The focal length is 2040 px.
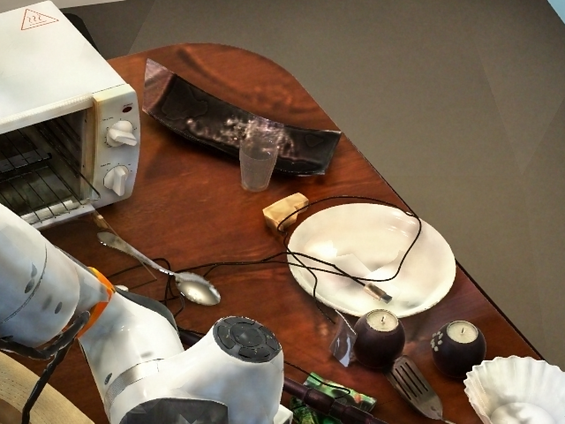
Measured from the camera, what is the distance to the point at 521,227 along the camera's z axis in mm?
4019

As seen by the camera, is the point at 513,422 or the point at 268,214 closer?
the point at 513,422

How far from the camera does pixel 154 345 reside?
2039 mm

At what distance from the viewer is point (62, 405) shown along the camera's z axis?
7.547 ft

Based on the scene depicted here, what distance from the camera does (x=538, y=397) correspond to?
2.52 metres

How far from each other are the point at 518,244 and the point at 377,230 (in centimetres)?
128.7

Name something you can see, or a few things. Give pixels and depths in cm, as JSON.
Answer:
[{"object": "clear cup", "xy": [256, 177], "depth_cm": 276.7}, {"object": "dark candle holder", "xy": [374, 341], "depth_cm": 251.6}, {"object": "flowered candle holder", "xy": [456, 343], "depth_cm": 251.6}, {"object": "notched tan block", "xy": [298, 200], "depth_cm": 275.0}, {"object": "spoon", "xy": [190, 286], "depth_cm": 261.2}]

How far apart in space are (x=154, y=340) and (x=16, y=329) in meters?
0.23

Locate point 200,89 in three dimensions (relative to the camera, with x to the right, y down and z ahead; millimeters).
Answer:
(-117, -175, 2919)

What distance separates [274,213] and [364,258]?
136 millimetres

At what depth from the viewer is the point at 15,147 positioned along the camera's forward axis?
106.15 inches

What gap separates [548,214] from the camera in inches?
159.78

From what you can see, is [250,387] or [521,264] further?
[521,264]

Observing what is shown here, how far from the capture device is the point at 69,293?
1866 mm

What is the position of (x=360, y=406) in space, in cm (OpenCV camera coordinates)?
(9.5, 23.7, 248.4)

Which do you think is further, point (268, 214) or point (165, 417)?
point (268, 214)

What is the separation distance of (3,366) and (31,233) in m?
0.51

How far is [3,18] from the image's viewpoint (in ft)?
8.83
